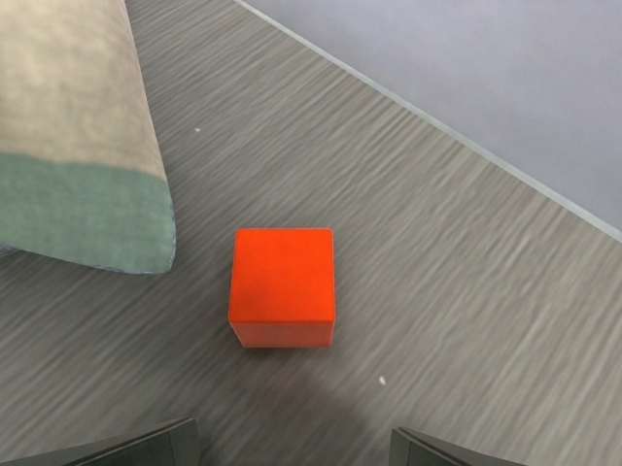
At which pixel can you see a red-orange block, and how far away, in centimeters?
(293, 262), 10.8 centimeters

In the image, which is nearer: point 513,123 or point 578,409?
point 578,409

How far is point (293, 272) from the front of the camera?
0.350 feet

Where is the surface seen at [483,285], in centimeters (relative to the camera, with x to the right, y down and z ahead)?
(5.3, 1.6, 13.2)

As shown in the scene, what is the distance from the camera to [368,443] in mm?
112

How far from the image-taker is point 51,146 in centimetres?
6.0

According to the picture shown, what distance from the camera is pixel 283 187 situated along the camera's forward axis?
15.0 cm

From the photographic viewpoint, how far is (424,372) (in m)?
0.120

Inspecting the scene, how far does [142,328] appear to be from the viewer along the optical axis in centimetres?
12.6

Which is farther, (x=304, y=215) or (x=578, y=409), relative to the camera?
(x=304, y=215)

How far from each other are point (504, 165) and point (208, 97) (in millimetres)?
134

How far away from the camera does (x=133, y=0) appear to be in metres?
0.200

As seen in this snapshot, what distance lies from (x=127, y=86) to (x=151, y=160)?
0.46 inches

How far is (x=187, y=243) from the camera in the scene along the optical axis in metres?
0.140

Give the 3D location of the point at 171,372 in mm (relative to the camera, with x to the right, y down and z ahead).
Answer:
(-39, 39, 120)

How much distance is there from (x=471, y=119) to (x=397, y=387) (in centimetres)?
14.2

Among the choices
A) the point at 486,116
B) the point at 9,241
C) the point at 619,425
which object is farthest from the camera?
the point at 486,116

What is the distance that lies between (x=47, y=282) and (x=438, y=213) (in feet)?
0.416
